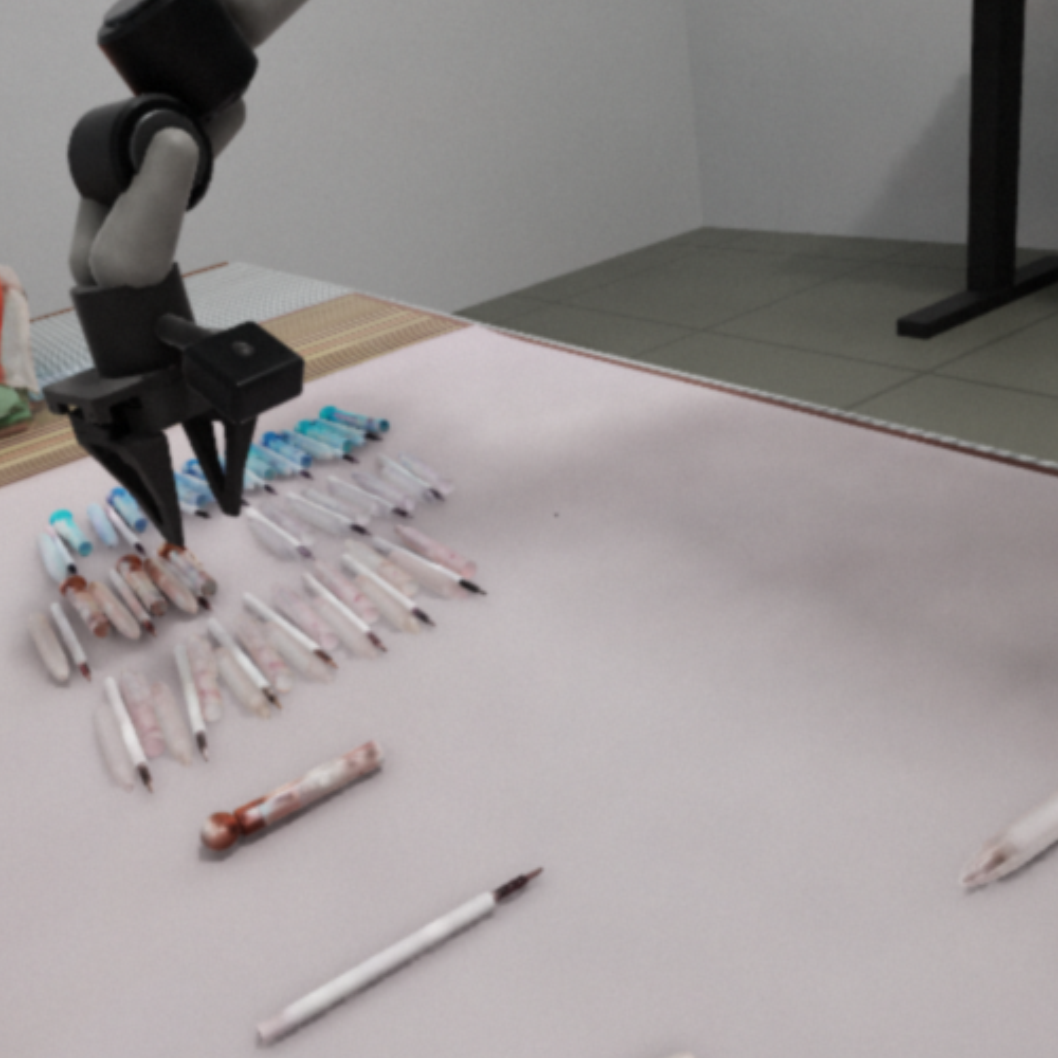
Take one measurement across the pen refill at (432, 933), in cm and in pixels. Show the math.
True size ≈ 10.9 cm
Endpoints: (260, 1034), (543, 869)
Size in pixels = √((543 − 260)² + (1034 − 869)²) = 328 px
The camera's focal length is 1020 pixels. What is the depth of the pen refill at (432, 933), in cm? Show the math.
Distance = focal length × true size ÷ size in pixels = 1020 × 10.9 ÷ 328 = 33.9 cm
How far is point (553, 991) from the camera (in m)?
0.316
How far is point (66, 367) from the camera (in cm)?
127.4
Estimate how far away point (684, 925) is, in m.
0.329
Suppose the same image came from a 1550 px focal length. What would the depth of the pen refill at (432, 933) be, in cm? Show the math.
Distance = focal length × true size ÷ size in pixels = 1550 × 10.9 ÷ 328 = 51.5 cm
